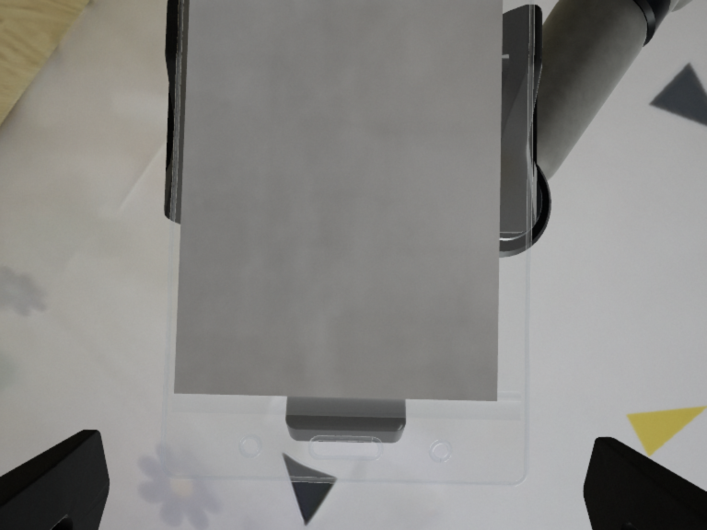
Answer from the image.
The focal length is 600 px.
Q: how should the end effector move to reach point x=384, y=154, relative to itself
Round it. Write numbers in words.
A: one centimetre to the right, five centimetres up, four centimetres forward
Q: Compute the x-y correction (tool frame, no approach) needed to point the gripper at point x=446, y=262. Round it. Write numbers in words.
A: two centimetres to the right, three centimetres up
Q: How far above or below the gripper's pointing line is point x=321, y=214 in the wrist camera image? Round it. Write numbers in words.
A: four centimetres up
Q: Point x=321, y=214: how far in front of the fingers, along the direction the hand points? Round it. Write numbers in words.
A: three centimetres
